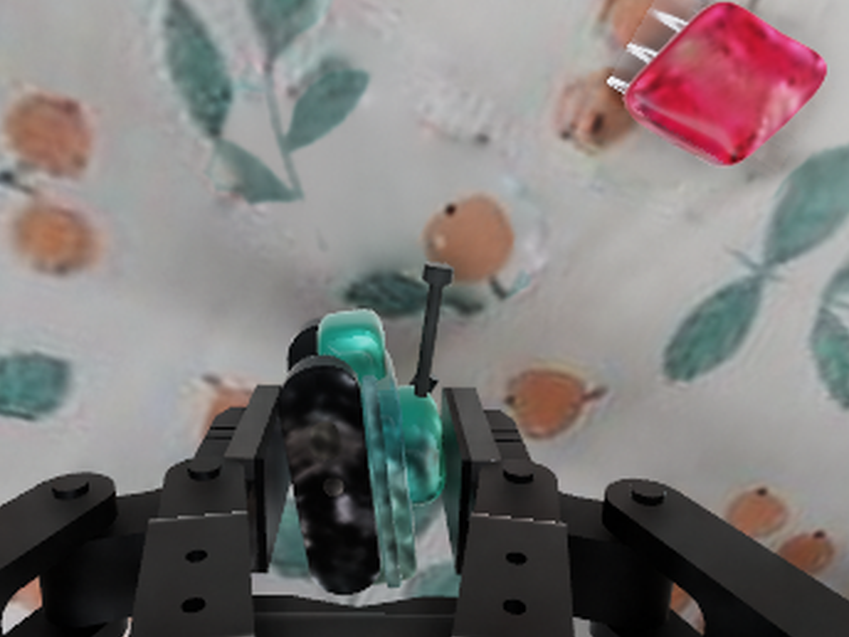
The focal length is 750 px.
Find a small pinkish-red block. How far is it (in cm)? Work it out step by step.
Position in the image: (753, 107)
Opposite edges: (634, 32), (802, 133)
Span in pixels = sqrt((802 - 634)^2 + (133 - 32)^2) = 196 px
Physical span ≈ 5.4 cm
Depth = focal length * physical span / span in pixels = 750 * 5.4 / 196 = 20.7 cm
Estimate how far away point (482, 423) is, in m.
0.139
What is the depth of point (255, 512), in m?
0.126
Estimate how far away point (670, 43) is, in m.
0.194
